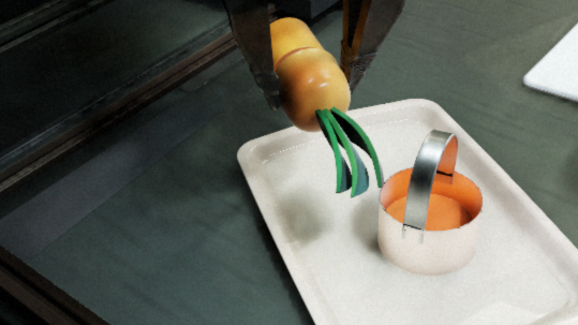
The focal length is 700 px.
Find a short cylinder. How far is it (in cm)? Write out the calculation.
Position in the image: (448, 253)
Edges: (431, 130), (431, 275)
Size in pixels = 275 - 130 = 145 px
Actual size: about 8.1 cm
Distance = focal length * actual size / size in pixels = 700 * 8.1 / 145 = 39.1 cm
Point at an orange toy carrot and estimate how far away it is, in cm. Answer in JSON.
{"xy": [314, 70], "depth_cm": 38.7}
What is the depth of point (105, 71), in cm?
59.9
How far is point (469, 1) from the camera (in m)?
0.634
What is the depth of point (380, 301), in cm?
38.0
